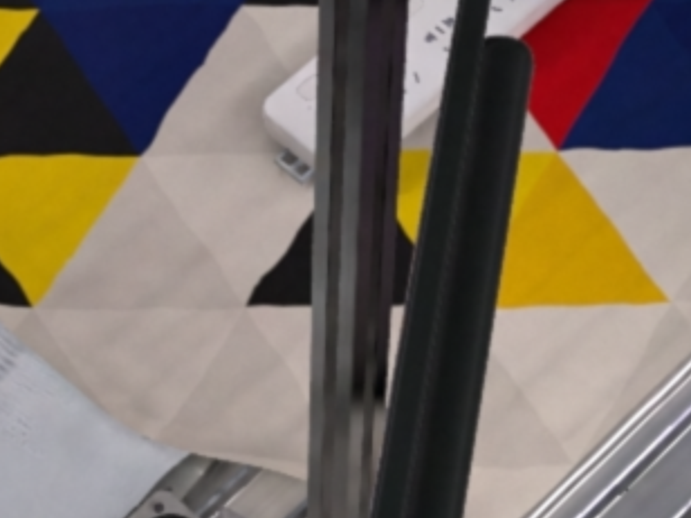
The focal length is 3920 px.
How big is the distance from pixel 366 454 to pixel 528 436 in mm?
173

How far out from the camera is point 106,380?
2.27 meters

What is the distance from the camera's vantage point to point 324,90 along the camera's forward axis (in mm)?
1810

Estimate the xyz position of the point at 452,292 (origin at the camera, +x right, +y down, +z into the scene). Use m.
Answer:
(0.048, 0.015, 1.767)

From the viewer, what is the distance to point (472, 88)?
1.74 meters

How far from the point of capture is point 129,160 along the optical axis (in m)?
2.36

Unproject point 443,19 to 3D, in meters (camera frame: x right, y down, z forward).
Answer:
(0.059, -0.146, 2.380)

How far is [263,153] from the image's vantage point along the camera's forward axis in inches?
92.93

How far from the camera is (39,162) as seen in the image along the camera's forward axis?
2.35 metres

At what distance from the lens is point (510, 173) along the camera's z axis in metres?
1.81

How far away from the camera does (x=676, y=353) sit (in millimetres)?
2291

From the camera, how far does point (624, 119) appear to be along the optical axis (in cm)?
237.7

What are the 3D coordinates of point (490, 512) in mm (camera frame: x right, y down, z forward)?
(82, 144, 2231)
